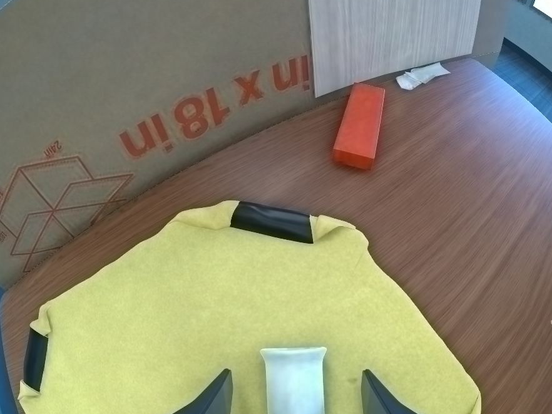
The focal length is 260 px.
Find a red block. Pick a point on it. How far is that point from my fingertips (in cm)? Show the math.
Where the fingertips would meet: at (296, 383), depth ≈ 9.3 cm
Red block: at (360, 135), depth ≈ 17.3 cm
Forward = object depth - fingertip depth = 17.3 - 9.3 = 8.0 cm
Right of the fingertips ≈ 4.4 cm
Down from the fingertips ≈ -12.5 cm
Distance = √(forward² + right² + down²) = √(8.0² + 4.4² + (-12.5)²) = 15.5 cm
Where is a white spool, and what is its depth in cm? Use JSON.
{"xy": [295, 377], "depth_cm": 8.6}
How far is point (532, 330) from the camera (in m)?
0.108
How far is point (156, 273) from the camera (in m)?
0.135
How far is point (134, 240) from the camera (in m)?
0.148
